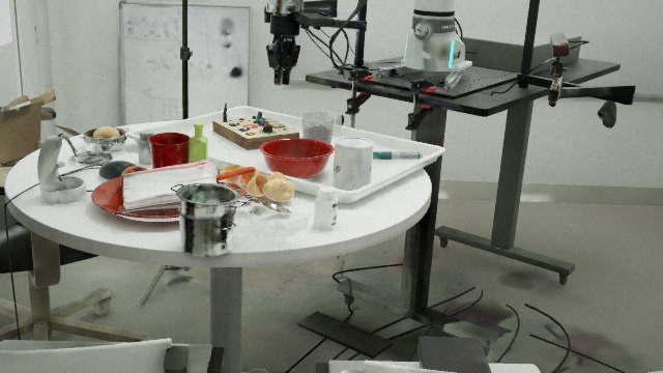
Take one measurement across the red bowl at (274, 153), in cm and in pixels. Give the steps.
Physical size ≈ 14.0 cm
Edges: (264, 158), (329, 158)
Size in the image = 329 - 264 = 65 px
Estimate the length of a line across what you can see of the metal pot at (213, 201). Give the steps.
Physical size ≈ 10.3 cm
Edges: (180, 201), (243, 201)
Size in the image = 243 - 180 = 63 px
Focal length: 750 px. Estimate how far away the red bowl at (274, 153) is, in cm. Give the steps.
Depth = focal length × physical size / size in the image = 750 × 14.0 / 65 = 161.5 cm
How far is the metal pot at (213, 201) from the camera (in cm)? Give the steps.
Depth = focal length × physical size / size in the image = 750 × 10.3 / 63 = 122.6 cm
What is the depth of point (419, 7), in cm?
206.9
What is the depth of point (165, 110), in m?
3.526
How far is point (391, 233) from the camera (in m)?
1.418
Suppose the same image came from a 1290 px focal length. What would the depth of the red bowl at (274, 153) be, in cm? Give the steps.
Depth = focal length × physical size / size in the image = 1290 × 14.0 / 65 = 277.8 cm
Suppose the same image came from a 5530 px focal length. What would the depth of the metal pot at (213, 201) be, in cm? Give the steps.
Depth = focal length × physical size / size in the image = 5530 × 10.3 / 63 = 904.1 cm
